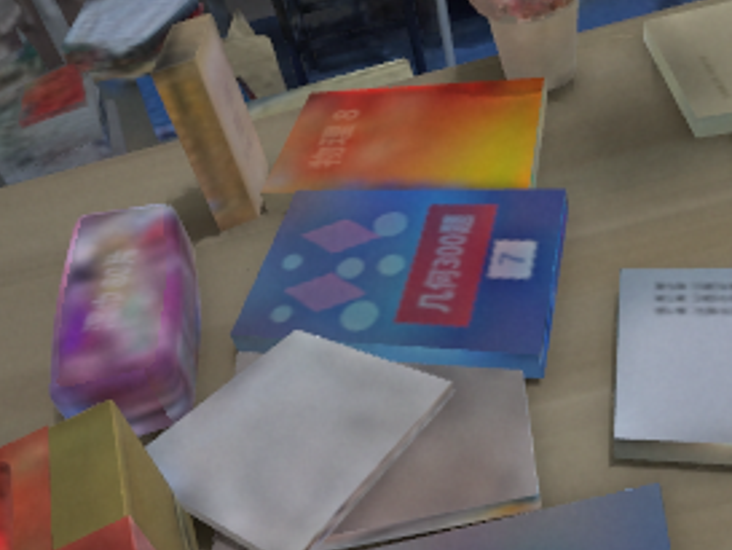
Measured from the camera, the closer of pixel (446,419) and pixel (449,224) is pixel (446,419).
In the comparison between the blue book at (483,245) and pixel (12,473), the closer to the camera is pixel (12,473).
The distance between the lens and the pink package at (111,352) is 23in.
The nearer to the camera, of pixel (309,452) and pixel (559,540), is pixel (559,540).
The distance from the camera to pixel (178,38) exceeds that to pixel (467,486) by 8in.
